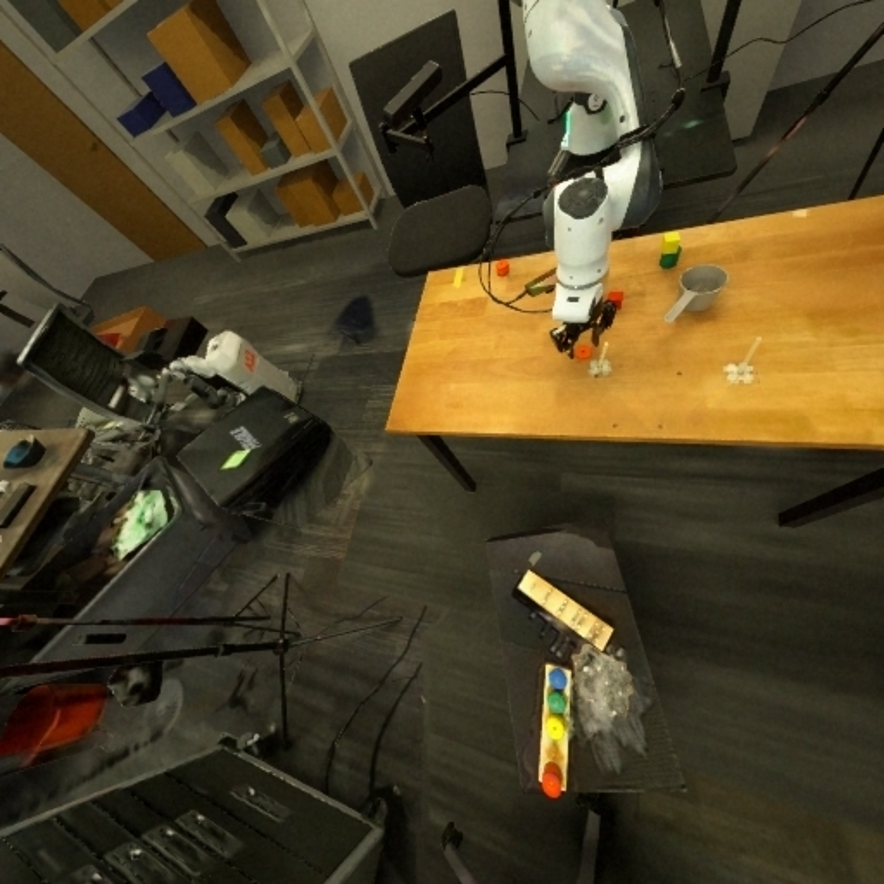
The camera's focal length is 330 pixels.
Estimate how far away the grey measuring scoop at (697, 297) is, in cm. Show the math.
True size ≈ 7.8 cm
Endpoints: (678, 285), (709, 305)
Apparent size = √((709 − 678)² + (305 − 285)²) = 37 px
Depth = focal length × true size ÷ apparent size = 330 × 7.8 ÷ 37 = 69.6 cm
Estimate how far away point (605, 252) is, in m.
0.543
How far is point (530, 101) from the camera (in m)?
1.275
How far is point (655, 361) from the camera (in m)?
0.733
